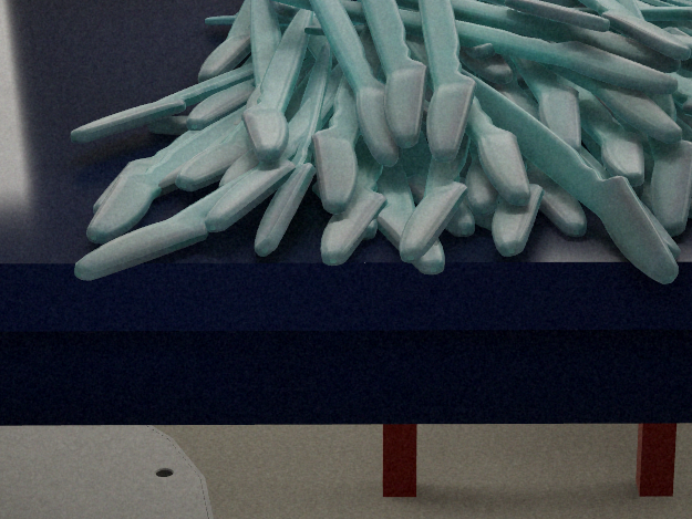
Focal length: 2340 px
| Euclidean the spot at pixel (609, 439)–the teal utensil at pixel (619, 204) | 1579 millimeters |
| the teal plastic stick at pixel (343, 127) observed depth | 685 millimeters |
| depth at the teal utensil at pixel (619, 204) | 639 millimeters |
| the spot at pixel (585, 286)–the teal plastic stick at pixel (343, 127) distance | 95 millimeters |
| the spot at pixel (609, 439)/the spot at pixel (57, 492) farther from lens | the spot at pixel (609, 439) |
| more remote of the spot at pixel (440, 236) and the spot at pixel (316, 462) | the spot at pixel (316, 462) |
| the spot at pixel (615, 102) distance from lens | 688 millimeters |
